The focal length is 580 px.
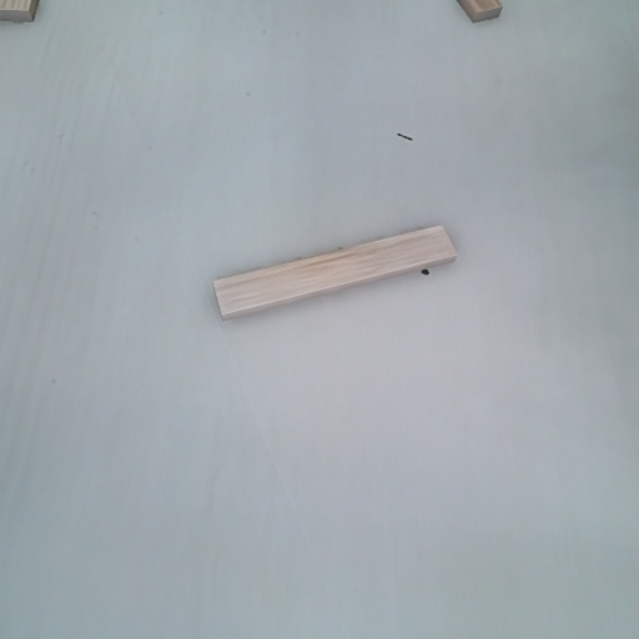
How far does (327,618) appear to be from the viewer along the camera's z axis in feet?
0.667

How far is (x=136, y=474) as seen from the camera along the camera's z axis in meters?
0.221

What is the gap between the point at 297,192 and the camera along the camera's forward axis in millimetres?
281

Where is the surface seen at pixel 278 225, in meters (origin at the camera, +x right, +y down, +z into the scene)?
(-0.019, -0.044, 0.273)

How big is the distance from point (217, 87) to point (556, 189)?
0.598 feet

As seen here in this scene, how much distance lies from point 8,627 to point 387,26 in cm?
33.8

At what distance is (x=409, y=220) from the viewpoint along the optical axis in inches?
10.93

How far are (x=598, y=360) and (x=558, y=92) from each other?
158mm

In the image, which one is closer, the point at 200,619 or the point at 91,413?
the point at 200,619

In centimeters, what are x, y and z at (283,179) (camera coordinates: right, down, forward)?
(-1.7, -6.9, 28.4)

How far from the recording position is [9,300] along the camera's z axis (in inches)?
9.81

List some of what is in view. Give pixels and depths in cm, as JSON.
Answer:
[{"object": "plain pale wooden stick", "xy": [242, 298], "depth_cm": 24.7}]

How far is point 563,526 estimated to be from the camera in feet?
0.725

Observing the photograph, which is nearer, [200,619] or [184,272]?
[200,619]

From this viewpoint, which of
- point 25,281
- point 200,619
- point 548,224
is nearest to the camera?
point 200,619

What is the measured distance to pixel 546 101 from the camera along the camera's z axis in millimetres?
316

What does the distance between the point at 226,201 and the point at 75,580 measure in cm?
17.0

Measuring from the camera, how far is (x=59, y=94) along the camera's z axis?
300 mm
